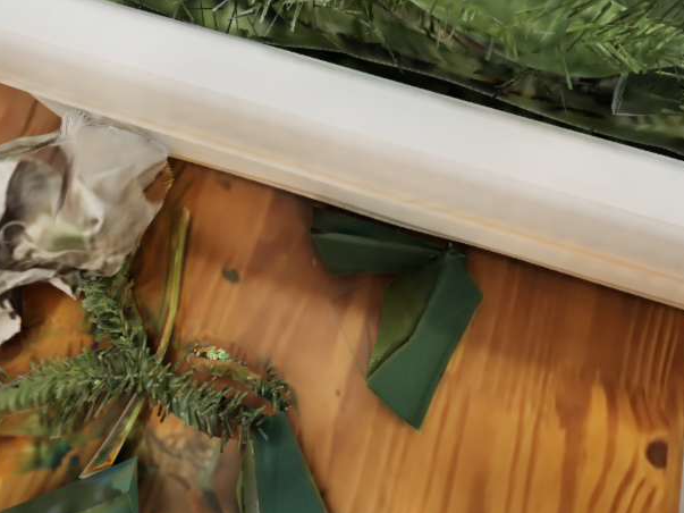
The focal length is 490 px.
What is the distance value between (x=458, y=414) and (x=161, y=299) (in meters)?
0.186

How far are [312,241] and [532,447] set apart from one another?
17.2 centimetres

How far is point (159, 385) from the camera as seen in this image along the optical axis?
0.895 feet

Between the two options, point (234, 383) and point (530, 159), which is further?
point (234, 383)

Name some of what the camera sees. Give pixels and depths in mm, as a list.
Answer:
- fir sprig (129, 341): 274 mm

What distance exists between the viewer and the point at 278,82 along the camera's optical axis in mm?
142

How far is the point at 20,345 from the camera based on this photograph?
0.993 ft

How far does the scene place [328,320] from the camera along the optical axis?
29.5 cm

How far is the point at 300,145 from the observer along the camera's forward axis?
0.146m

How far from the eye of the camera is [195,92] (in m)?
0.145

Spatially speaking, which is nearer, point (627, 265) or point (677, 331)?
point (627, 265)

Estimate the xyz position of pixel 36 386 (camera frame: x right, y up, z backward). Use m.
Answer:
(-0.158, -0.067, -0.271)

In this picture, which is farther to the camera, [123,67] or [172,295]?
[172,295]

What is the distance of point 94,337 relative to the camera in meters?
0.291

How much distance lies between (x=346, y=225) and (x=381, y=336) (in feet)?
0.228

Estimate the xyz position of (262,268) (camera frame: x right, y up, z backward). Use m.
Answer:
(-0.048, -0.007, -0.306)

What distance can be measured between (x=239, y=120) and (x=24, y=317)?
9.35 inches

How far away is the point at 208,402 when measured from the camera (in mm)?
262
